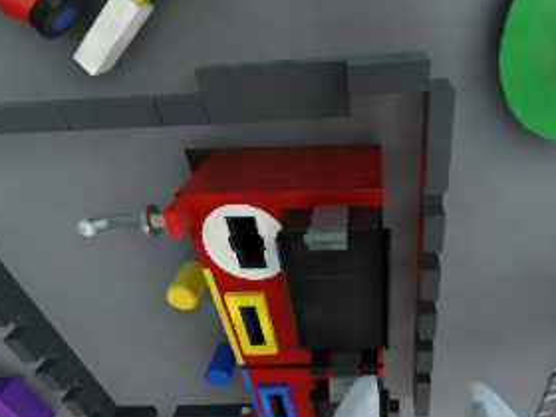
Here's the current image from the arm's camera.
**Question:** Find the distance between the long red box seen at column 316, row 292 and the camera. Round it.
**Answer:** Around 13 cm.

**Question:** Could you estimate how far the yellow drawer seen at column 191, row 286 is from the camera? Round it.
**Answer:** I'd say 16 cm.

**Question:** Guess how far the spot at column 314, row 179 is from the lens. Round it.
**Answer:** Looks like 12 cm.

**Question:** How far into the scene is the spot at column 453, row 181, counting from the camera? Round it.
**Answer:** The spot at column 453, row 181 sits about 15 cm away.

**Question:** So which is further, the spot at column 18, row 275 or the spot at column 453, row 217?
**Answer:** The spot at column 18, row 275 is the farther one.

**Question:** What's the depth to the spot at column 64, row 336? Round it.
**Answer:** About 23 cm.

